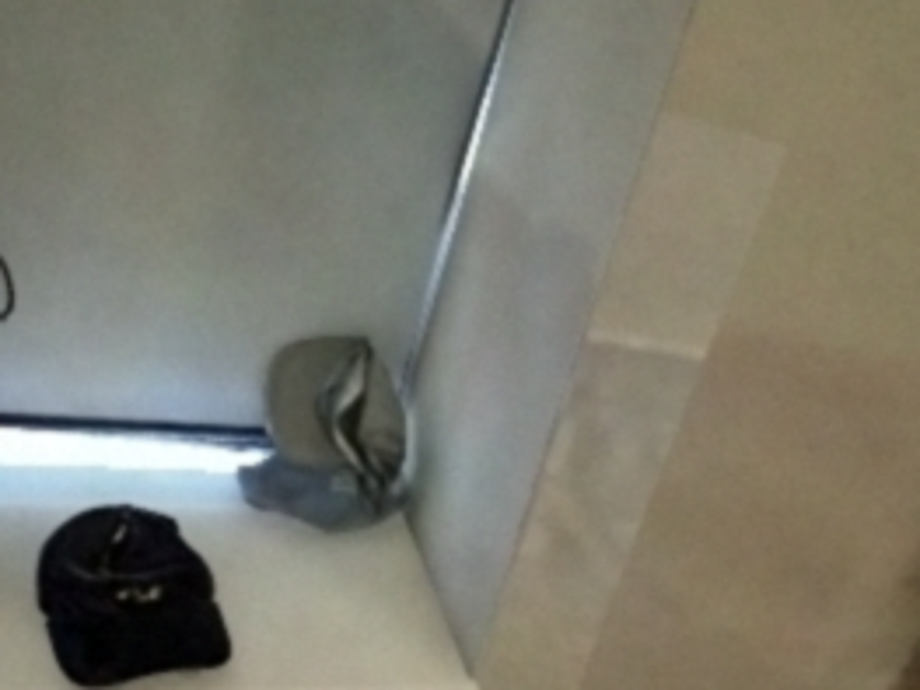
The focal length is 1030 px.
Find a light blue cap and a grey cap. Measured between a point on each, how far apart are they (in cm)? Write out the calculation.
Light blue cap: pixel (302, 502), depth ≈ 129.4 cm
Grey cap: pixel (344, 376), depth ≈ 139.2 cm
Offset in the image plane ≈ 16.7 cm
Depth offset = 139.2 − 129.4 = 9.8 cm
Distance = √(offset in the image plane² + depth offset²) = √(16.7² + 9.8²) = 19.4 cm
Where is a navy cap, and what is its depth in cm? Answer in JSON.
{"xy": [141, 579], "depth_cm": 106.7}
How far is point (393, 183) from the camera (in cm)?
130.5
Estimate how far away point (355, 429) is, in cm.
140.8
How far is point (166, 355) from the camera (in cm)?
128.6
